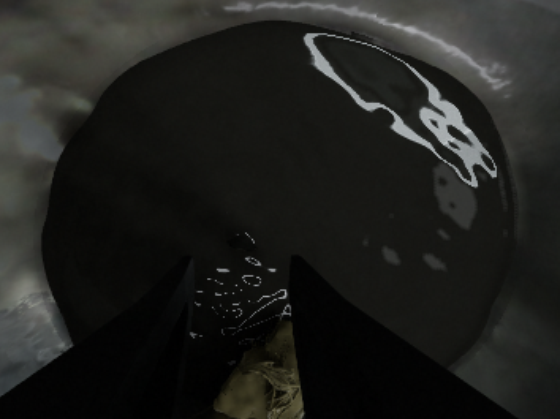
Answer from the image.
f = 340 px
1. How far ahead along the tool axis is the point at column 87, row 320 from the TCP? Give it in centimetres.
1.7 cm
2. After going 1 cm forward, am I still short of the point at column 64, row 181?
yep
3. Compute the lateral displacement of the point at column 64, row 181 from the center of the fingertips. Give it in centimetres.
6.8 cm to the left
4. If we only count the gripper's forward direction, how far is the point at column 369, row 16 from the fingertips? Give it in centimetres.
3.5 cm
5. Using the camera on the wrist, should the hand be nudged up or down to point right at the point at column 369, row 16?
up
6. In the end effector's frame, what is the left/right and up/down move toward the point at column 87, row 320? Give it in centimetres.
6.8 cm to the left, 4.3 cm down
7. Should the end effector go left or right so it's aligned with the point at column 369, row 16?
right
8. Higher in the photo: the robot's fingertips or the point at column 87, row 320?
the robot's fingertips
